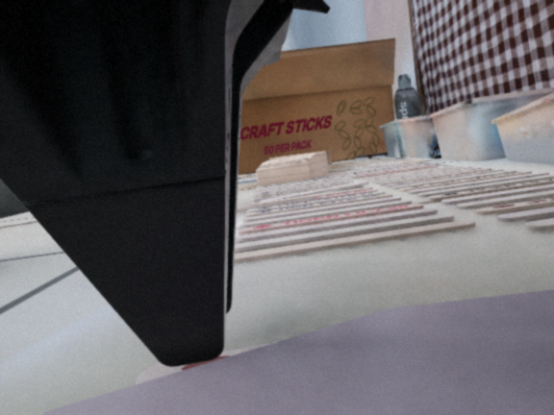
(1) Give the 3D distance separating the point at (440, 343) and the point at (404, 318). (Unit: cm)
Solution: 1.1 cm.
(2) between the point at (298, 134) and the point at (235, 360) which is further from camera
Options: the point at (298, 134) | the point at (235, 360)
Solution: the point at (298, 134)
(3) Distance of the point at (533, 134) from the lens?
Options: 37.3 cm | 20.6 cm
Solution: 37.3 cm
